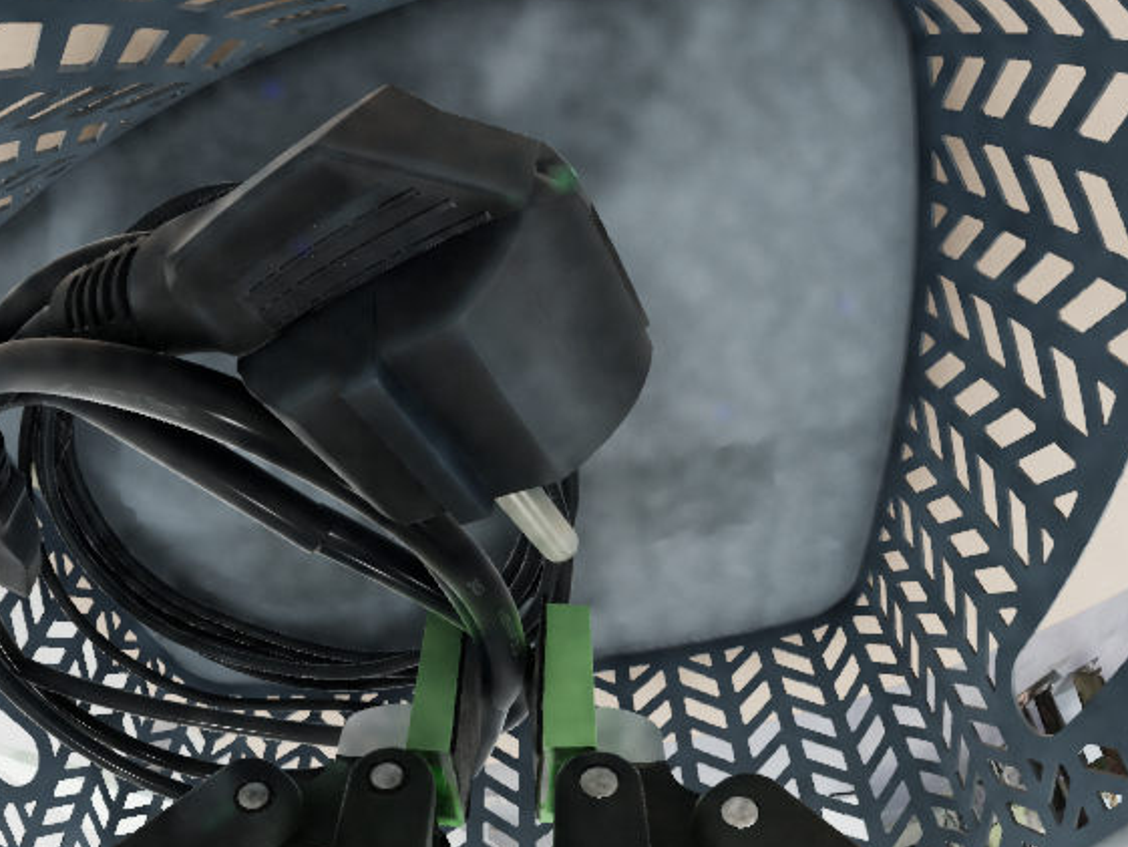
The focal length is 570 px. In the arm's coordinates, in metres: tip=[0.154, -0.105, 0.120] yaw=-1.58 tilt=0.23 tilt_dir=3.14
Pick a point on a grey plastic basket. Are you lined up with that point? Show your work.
Grey plastic basket: pixel (809, 268)
Going straight down, the gripper lands at: (512, 491)
Error right in the image ~ 0.067 m
Error up in the image ~ 0.065 m
Image right, in the arm's axes = (cos(yaw), sin(yaw)) = (cos(-1.58), sin(-1.58)) = (-0.009, -1.000)
Image up, in the arm's axes = (-sin(yaw), cos(yaw)) = (1.000, -0.009)
Move = error right * image right + error up * image up = 0.067 * (-0.009, -1.000) + 0.065 * (1.000, -0.009) = (0.064, -0.068) m
Goal = tip + move = (0.154, -0.105) + (0.064, -0.068) = (0.218, -0.173) m
Length of the move = sqrt(0.064**2 + (-0.068)**2) = 0.093 m
Lined up (within 0.02 m)? 0.093 >= 0.02, so no
